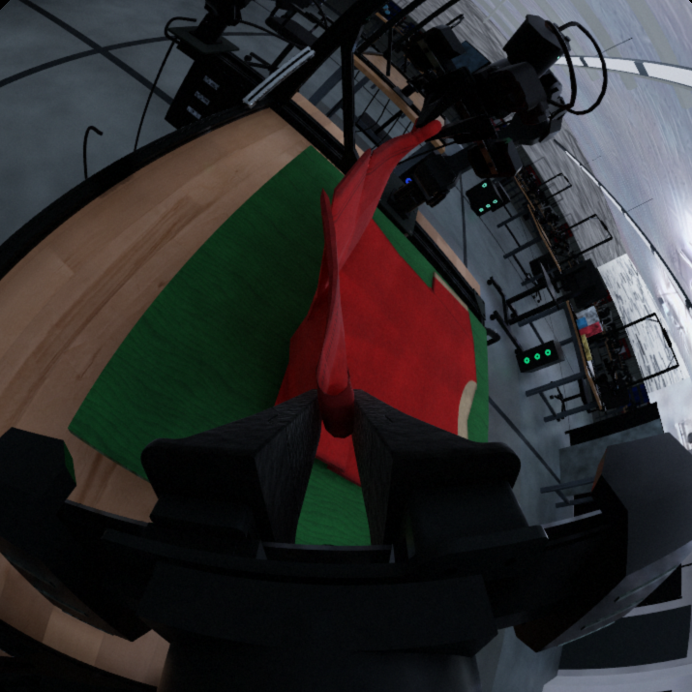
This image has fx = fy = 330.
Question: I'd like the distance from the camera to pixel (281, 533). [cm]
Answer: Approx. 7.7 cm.

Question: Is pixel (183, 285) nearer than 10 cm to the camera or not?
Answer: No.

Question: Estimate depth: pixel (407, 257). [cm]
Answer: Approx. 46.8 cm.

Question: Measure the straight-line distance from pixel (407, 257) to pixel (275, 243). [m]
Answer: Approx. 0.233 m.

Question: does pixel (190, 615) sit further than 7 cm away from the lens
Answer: No.

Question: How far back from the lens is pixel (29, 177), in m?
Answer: Approx. 0.738 m.

